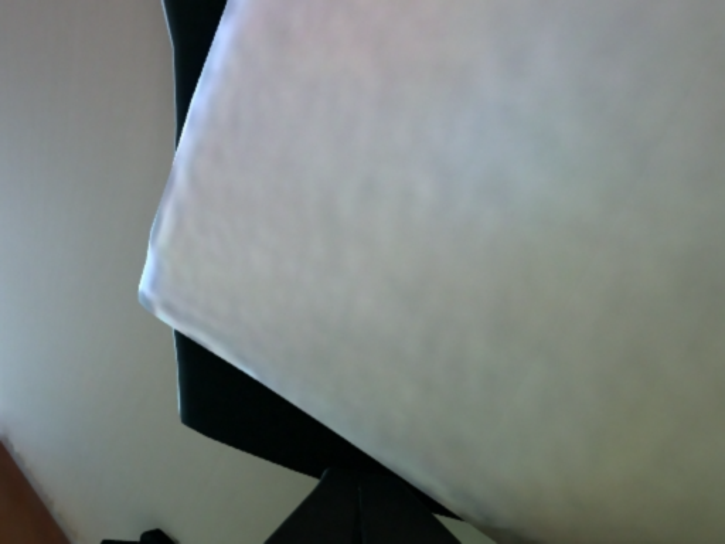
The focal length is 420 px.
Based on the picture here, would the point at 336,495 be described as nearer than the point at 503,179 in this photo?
No

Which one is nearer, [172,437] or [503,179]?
[503,179]

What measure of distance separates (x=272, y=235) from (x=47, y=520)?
1.366 ft

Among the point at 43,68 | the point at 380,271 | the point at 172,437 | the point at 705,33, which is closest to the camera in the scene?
the point at 705,33

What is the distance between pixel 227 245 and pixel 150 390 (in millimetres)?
131

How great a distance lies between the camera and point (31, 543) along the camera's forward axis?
1.071ft

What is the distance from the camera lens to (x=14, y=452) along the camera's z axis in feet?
1.101

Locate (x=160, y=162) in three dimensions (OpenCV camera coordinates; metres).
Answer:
(-0.060, -0.033, 0.126)

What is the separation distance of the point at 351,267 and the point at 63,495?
35.1 cm

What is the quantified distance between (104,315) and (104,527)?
0.584ft

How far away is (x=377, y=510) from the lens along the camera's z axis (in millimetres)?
66

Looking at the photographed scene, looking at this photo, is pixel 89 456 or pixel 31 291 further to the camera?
pixel 89 456

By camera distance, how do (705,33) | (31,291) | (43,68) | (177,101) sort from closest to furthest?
(705,33) < (177,101) < (43,68) < (31,291)

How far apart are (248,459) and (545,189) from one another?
0.141 metres

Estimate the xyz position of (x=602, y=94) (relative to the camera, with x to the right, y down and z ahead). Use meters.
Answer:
(0.024, -0.018, 0.043)

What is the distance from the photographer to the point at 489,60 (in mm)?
47

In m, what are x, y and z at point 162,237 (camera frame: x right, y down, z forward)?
(-0.039, -0.007, 0.082)

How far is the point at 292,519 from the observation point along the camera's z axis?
6.4cm

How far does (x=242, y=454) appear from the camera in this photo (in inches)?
5.92

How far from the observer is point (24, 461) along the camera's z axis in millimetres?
326

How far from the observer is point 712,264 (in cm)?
4.2

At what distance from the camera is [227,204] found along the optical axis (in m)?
0.072

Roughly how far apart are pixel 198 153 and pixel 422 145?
41 mm
